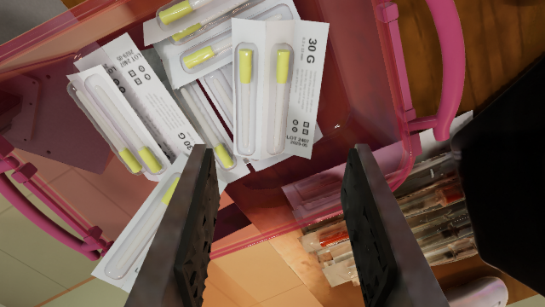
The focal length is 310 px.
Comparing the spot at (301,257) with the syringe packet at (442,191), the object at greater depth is the spot at (301,257).
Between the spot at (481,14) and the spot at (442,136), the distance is 102 millimetres.
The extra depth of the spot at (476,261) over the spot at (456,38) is 206 millimetres.
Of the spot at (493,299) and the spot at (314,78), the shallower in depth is the spot at (314,78).
